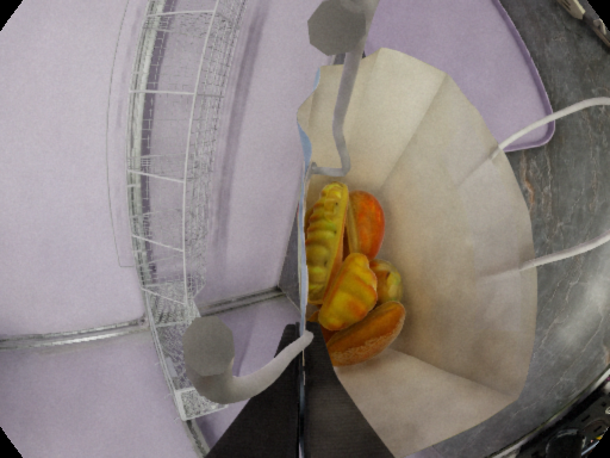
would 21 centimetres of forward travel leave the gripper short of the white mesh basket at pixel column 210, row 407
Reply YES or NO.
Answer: NO.
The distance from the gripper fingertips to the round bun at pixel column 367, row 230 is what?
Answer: 19.7 centimetres.
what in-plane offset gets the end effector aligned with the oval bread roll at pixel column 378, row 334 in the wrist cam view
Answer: Right 7.8 centimetres, then down 12.1 centimetres.
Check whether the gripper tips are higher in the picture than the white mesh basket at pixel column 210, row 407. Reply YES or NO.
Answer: YES.
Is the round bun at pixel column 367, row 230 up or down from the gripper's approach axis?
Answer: Down.
